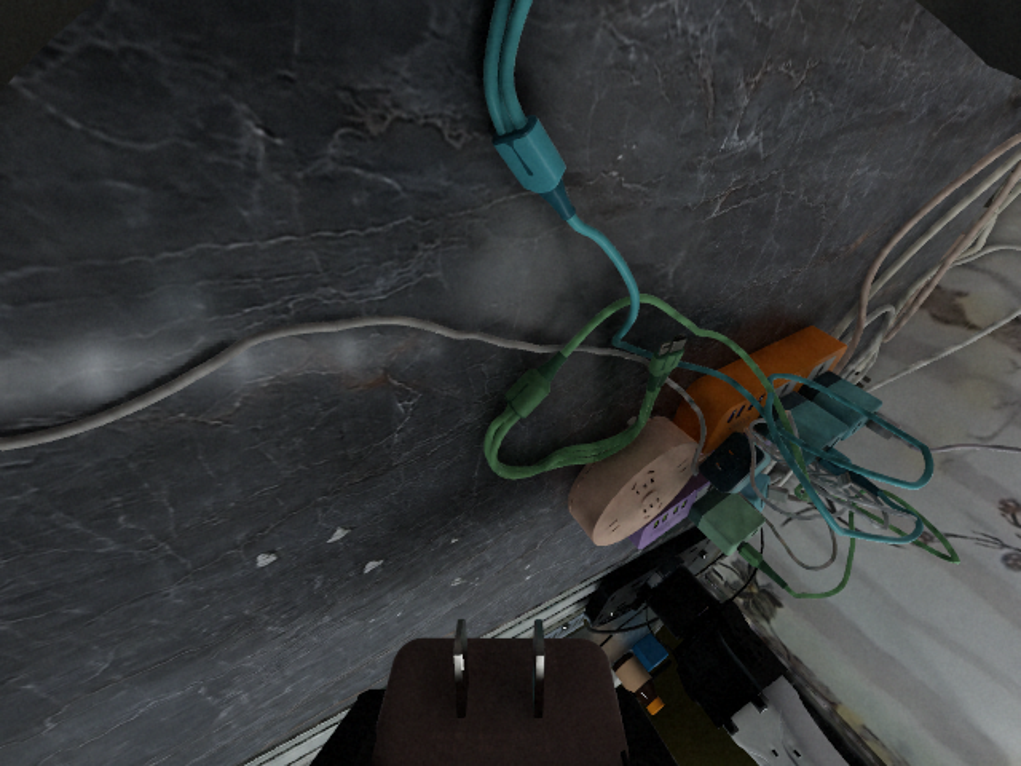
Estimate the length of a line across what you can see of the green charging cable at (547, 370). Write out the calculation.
Real span: about 6.1 cm
Edges: (512, 409), (606, 306)
Span in the image = sqrt((606 - 512)^2 + (409 - 306)^2) = 139 px
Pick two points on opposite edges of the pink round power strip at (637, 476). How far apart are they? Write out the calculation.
Real span: about 9.3 cm
Edges: (579, 523), (689, 436)
Span in the image = sqrt((689 - 579)^2 + (523 - 436)^2) = 140 px
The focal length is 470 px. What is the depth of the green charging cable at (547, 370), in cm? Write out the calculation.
Distance = focal length * real span / span in the image = 470 * 6.1 / 139 = 20.6 cm
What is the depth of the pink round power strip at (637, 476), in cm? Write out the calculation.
Distance = focal length * real span / span in the image = 470 * 9.3 / 140 = 31.2 cm
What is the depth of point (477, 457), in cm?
23.5
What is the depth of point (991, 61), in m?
0.011
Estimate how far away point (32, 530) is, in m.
0.133
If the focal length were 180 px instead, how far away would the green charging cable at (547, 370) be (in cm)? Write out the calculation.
Distance = focal length * real span / span in the image = 180 * 6.1 / 139 = 7.9 cm
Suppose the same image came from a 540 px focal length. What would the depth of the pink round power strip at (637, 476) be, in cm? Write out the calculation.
Distance = focal length * real span / span in the image = 540 * 9.3 / 140 = 35.9 cm
